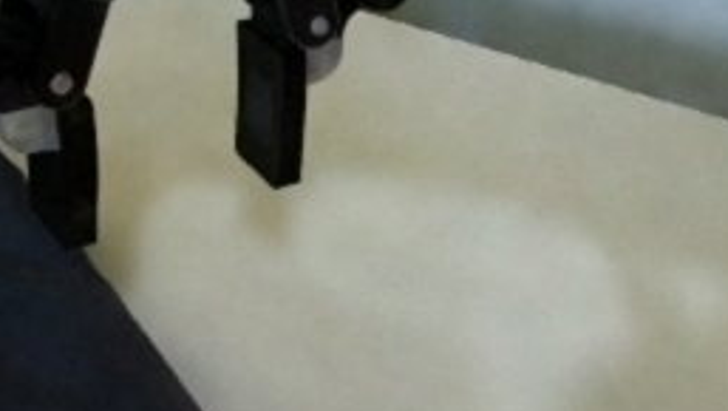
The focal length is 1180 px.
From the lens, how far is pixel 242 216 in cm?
38.5

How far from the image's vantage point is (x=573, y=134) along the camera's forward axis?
1.484 feet

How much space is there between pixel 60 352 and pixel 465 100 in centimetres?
23.4

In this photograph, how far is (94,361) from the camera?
275 millimetres

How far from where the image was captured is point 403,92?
1.530 feet

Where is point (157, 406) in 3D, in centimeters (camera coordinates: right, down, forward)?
(-4.7, 4.6, 26.6)

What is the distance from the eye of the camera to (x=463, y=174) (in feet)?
1.38

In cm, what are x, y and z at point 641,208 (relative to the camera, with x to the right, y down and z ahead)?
(9.7, 0.1, 41.4)

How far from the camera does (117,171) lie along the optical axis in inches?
15.72

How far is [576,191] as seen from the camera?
0.42m

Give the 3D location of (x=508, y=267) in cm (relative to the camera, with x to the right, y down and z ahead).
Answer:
(4.6, 2.0, 37.7)

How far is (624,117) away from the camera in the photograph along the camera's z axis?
46.8cm

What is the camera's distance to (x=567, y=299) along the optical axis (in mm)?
367
